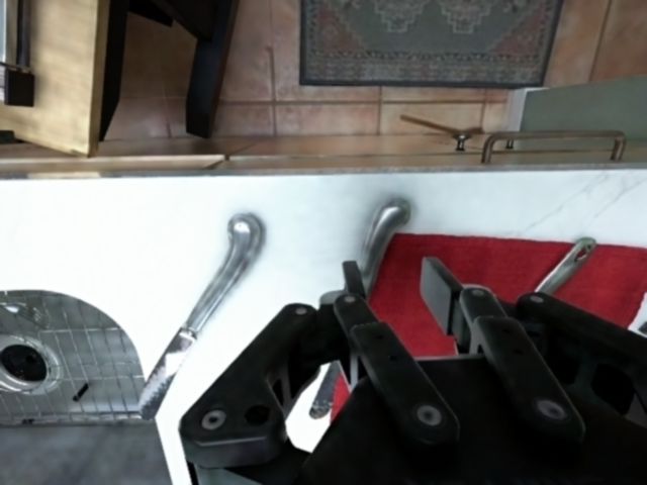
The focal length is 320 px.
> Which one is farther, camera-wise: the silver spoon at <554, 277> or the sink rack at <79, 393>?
sink rack
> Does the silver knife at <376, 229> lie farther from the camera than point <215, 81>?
No.
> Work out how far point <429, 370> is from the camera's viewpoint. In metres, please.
0.090
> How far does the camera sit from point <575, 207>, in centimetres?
25.9
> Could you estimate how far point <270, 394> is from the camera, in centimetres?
8.0
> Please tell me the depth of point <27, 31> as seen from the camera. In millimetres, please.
367
